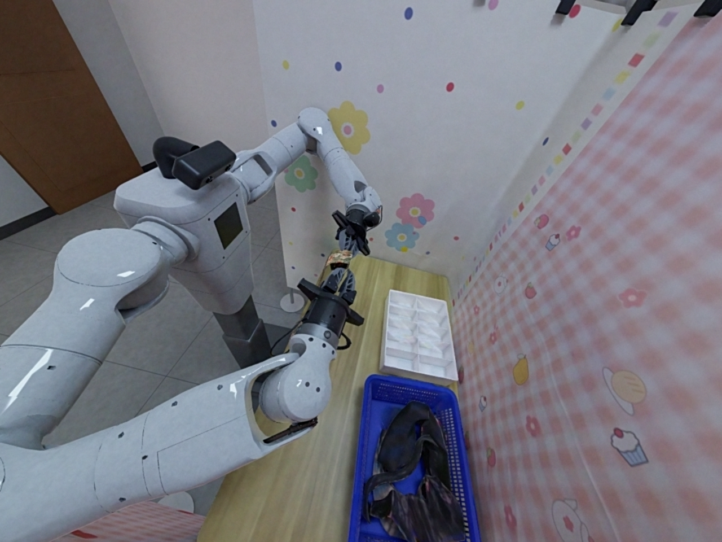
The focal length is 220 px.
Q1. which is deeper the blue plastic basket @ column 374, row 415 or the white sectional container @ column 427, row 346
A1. The white sectional container

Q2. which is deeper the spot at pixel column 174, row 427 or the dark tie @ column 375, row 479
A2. The dark tie @ column 375, row 479

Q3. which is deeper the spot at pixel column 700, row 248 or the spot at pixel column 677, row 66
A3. The spot at pixel column 677, row 66

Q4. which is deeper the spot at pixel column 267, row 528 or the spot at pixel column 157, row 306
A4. The spot at pixel column 157, row 306

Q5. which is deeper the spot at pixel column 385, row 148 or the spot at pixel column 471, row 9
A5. The spot at pixel column 385, row 148

